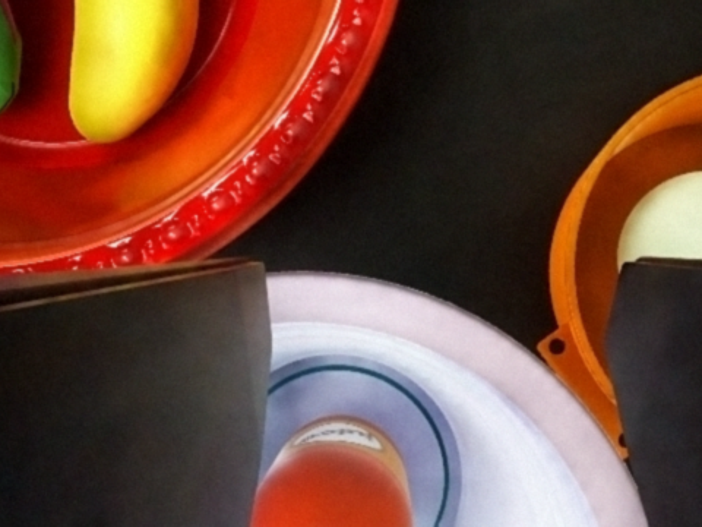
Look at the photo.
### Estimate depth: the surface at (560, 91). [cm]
~25.5 cm

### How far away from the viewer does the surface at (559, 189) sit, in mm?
~255 mm

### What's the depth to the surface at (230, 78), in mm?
~248 mm

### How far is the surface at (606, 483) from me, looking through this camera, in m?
~0.131 m

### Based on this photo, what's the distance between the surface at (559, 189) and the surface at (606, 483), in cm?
~13.4 cm

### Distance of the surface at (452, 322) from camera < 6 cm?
no

